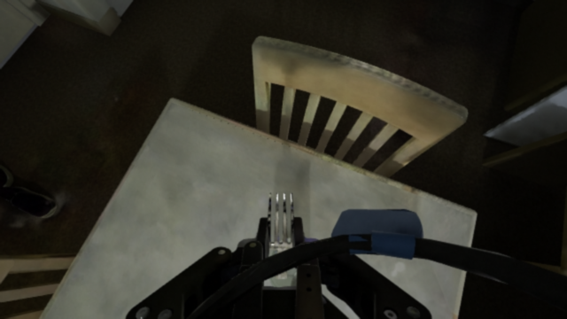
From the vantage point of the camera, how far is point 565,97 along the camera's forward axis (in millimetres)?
964

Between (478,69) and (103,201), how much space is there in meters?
2.35

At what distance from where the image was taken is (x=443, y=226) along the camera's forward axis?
0.48m

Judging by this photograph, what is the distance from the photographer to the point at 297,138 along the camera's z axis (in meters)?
1.34

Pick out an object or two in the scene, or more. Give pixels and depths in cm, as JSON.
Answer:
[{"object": "shoe", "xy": [16, 195], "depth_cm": 119.2}, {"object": "fork", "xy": [278, 246], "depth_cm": 19.2}, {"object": "wooden chair", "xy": [441, 120], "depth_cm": 42.2}]

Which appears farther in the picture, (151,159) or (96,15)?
(96,15)

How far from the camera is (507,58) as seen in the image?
1441mm

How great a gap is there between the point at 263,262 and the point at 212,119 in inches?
20.91

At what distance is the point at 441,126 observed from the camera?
43.0 centimetres

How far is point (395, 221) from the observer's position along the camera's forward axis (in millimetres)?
65

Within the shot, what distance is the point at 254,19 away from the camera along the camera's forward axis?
61.95 inches

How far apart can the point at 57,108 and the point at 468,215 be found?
81.75 inches

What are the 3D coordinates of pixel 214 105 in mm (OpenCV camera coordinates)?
(-420, -334, 1409)

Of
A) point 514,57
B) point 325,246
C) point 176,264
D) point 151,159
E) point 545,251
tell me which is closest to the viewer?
point 325,246

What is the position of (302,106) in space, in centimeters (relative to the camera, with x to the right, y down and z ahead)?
(11.5, -31.8, 139.0)

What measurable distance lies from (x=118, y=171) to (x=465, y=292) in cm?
191.6

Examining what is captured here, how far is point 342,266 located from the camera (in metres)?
0.13

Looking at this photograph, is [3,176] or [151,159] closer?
[151,159]
